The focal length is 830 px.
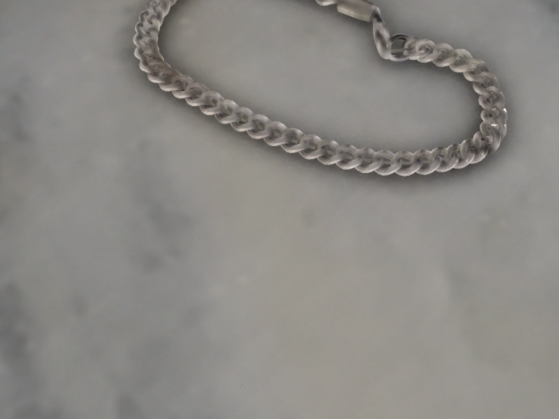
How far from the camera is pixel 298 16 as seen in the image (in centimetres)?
18.3

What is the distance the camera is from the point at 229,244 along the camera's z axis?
16.4 centimetres

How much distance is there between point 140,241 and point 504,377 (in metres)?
0.07

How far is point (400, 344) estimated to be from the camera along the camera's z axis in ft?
0.51

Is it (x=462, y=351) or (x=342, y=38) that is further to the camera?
(x=342, y=38)

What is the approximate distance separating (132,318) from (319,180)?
1.80 inches

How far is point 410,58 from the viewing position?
17.5cm

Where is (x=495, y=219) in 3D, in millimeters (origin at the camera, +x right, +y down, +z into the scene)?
(43, 2, 163)

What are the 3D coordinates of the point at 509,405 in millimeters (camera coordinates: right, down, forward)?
(42, 35, 150)

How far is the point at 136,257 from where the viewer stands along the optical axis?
16.3cm

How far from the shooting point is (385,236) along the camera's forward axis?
0.16m

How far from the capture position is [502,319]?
156 mm

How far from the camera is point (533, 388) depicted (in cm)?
15.1

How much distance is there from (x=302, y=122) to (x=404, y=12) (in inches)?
1.39

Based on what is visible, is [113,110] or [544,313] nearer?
[544,313]

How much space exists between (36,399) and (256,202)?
0.06 metres

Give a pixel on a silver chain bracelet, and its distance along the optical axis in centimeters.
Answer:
(359, 6), 17.9 centimeters
